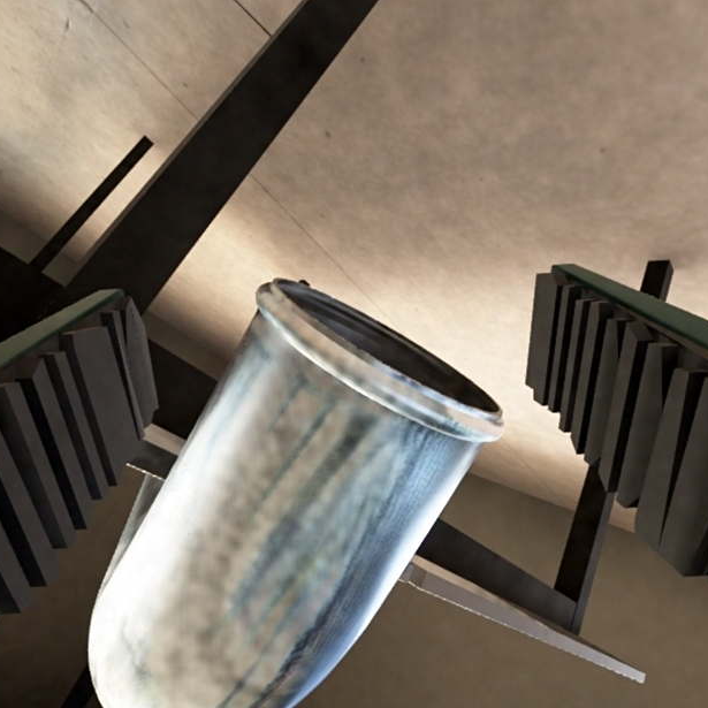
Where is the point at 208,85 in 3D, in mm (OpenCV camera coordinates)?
(-474, -880, 1357)

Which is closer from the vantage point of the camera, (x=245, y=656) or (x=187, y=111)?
(x=245, y=656)

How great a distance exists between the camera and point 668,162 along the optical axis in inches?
35.59

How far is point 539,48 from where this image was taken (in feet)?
2.669

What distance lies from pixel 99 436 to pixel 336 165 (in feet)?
4.958

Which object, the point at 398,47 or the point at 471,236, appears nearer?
the point at 398,47

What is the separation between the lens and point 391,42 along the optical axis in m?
0.939

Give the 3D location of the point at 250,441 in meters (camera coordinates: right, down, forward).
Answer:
(-0.031, 0.026, 0.134)

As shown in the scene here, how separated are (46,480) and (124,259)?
299mm

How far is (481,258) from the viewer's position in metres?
1.518

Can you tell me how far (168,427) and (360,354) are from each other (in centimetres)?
27.4

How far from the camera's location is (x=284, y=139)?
1.430 meters

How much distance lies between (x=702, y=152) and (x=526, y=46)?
1.367 ft

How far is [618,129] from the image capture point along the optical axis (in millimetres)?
887

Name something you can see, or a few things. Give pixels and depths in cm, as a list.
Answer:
- long curved silver pipe (330, 436): 12.5 cm

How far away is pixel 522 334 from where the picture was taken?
6.112ft

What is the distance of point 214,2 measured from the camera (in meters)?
1.061

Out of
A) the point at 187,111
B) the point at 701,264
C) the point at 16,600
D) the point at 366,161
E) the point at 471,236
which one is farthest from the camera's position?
the point at 187,111
